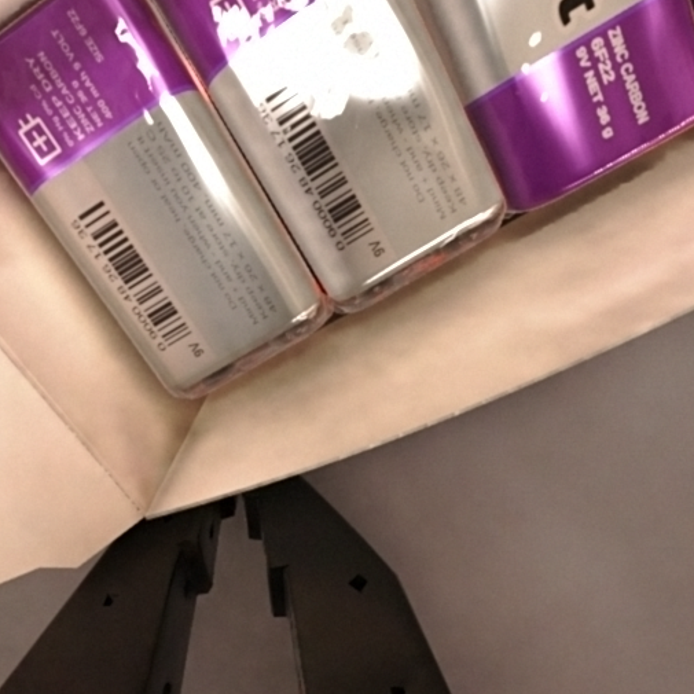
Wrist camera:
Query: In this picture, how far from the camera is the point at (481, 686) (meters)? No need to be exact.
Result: approx. 0.10 m
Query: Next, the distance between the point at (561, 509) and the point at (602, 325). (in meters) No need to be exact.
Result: approx. 0.06 m
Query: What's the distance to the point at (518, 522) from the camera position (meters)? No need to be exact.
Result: approx. 0.09 m
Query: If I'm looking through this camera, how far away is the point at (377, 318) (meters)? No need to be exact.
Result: approx. 0.07 m
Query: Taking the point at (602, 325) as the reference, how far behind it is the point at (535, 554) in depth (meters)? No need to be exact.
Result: approx. 0.05 m
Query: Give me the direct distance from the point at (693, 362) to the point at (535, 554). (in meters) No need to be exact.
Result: approx. 0.05 m
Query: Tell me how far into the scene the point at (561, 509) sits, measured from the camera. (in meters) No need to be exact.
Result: approx. 0.09 m
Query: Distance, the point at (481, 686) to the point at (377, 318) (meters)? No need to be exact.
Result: approx. 0.09 m
